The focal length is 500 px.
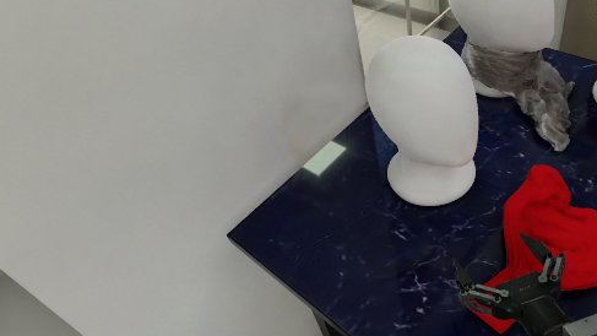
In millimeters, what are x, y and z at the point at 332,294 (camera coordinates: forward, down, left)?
(848, 215, -58)

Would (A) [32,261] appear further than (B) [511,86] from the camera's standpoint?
No

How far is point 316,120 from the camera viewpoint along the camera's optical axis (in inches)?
42.31

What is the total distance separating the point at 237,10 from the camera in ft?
2.67

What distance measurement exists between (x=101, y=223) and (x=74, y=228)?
0.04 meters

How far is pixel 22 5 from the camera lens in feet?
1.97

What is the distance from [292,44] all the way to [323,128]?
22.9cm

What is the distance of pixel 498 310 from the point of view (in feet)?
2.07

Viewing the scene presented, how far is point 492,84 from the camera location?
40.92 inches

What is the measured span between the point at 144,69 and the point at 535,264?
0.66 metres

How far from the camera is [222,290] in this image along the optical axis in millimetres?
1089

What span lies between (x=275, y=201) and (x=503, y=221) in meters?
0.43

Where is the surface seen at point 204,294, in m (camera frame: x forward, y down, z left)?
(1.052, 0.266, 0.198)

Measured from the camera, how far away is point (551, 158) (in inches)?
36.76

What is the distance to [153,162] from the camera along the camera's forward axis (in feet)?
2.71

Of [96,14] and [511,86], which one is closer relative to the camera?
[96,14]

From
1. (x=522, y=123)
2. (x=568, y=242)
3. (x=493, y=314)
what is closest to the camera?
(x=493, y=314)
